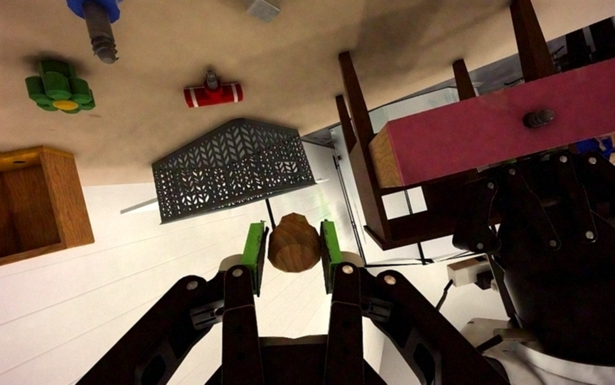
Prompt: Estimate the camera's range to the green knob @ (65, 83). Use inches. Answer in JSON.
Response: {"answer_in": 7.2}

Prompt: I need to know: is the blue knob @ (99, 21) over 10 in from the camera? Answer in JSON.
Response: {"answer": false}

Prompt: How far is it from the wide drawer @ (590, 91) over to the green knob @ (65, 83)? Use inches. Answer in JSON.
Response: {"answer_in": 15.4}

